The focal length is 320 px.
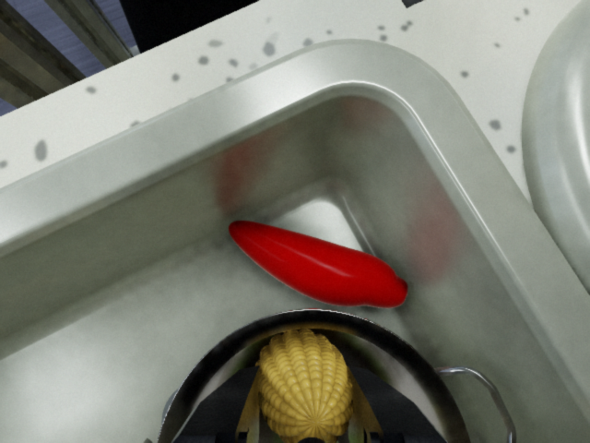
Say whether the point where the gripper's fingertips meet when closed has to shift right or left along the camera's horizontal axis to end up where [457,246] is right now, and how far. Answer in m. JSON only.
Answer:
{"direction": "right", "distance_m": 0.046}

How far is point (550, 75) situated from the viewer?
0.091 metres

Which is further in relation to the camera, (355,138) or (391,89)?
(355,138)

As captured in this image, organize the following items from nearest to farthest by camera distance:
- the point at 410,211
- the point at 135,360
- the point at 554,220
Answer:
the point at 554,220
the point at 410,211
the point at 135,360

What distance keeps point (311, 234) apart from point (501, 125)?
3.50 inches

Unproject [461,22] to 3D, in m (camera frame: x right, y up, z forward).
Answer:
(0.053, 0.063, 0.102)

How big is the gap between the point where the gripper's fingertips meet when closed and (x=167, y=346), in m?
0.070

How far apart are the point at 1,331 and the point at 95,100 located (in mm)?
112

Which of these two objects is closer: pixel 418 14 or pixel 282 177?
pixel 418 14

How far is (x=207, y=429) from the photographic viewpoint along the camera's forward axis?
72 millimetres

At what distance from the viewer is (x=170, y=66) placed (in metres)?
0.099

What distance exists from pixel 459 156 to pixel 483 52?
39 mm

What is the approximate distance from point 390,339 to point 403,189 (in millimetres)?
50

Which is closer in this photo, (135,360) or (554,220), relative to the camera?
(554,220)

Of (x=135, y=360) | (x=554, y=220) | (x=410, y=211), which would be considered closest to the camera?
(x=554, y=220)

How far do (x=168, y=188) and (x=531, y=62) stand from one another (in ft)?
0.389

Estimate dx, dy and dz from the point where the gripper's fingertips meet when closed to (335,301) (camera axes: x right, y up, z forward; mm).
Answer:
(13, 34, 13)

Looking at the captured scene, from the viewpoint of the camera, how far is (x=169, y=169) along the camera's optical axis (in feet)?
0.294

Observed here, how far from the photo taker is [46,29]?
2.399 feet

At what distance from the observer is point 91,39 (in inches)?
16.83

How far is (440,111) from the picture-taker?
9.1 cm

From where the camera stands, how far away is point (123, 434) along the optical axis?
0.142 m

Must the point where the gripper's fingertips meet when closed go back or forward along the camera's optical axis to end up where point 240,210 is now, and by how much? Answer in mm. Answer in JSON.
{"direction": "forward", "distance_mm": 24}

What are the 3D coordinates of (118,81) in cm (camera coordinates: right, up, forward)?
(-5.4, 4.3, 9.8)

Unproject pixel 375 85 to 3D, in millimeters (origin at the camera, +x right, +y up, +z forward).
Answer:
(23, 39, 93)

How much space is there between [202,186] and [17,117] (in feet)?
0.188

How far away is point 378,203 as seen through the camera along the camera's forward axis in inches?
5.30
